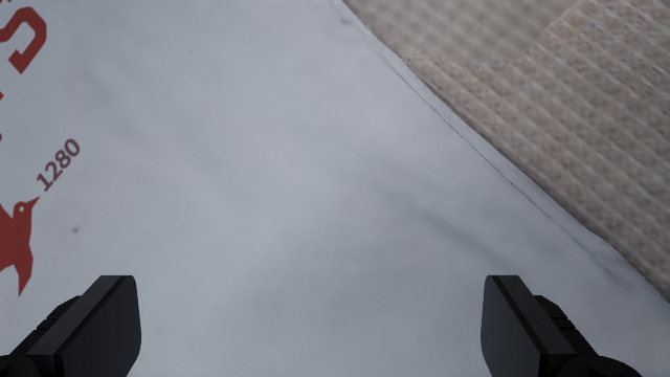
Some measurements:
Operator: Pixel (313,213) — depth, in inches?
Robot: 11.7 in
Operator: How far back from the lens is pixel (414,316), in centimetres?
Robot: 27.7 cm
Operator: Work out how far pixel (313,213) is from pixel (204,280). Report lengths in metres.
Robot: 0.073 m
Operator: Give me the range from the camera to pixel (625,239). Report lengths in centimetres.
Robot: 25.6 cm
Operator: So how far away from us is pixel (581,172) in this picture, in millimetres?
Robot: 264 mm
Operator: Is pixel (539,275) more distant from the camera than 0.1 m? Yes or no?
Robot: Yes
